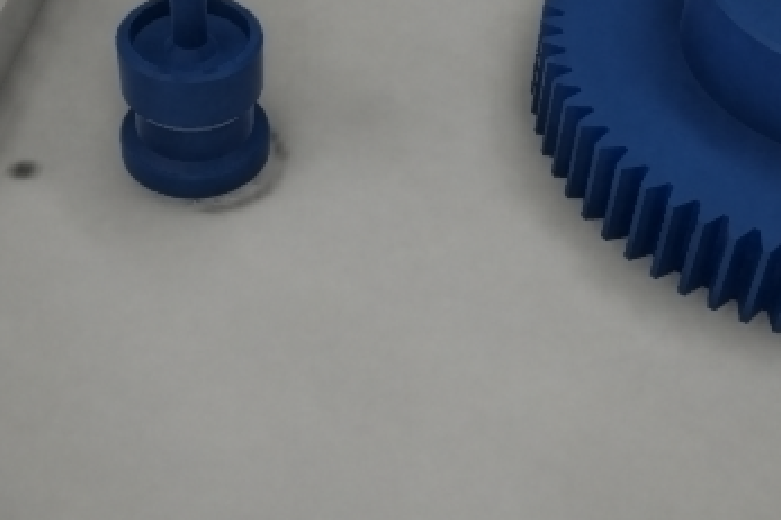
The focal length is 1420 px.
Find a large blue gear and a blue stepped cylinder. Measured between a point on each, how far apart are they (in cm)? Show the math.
Large blue gear: at (743, 79), depth ≈ 13.8 cm
Blue stepped cylinder: at (167, 127), depth ≈ 13.2 cm
Gap across the image ≈ 5.4 cm
Depth gap = 13.8 - 13.2 = 0.6 cm
Straight-line distance = √(gap across the image² + depth gap²) = √(5.4² + 0.6²) = 5.4 cm
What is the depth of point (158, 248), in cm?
13.2
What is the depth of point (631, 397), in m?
0.126
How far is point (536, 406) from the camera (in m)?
0.124
